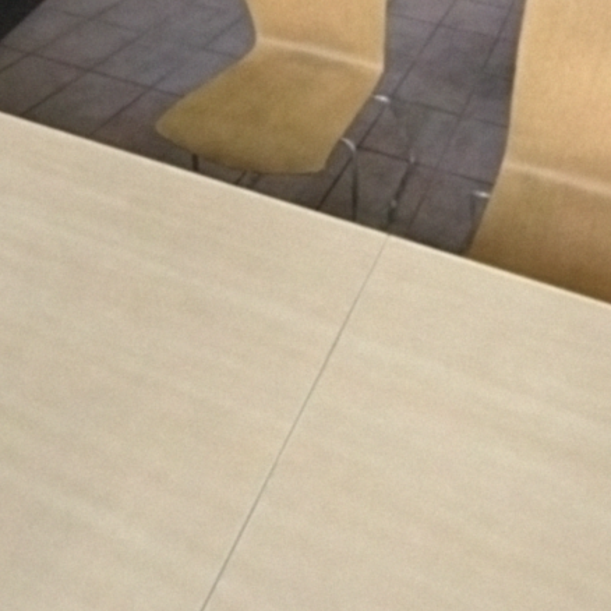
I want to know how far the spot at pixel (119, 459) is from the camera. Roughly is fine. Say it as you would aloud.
Forty-three centimetres.
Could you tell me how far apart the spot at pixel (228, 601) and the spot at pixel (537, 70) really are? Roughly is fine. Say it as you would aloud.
Seventy-five centimetres.
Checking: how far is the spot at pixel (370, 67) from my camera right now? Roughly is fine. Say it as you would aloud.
Ninety-nine centimetres.
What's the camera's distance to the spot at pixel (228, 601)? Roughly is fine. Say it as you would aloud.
Thirty-seven centimetres.
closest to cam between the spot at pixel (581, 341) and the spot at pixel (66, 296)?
The spot at pixel (581, 341).
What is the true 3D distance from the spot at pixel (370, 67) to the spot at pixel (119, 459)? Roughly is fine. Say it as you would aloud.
Ninety-five centimetres.
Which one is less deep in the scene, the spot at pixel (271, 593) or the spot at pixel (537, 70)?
The spot at pixel (271, 593).
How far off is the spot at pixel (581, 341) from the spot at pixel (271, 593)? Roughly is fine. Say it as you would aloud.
Twenty-nine centimetres.
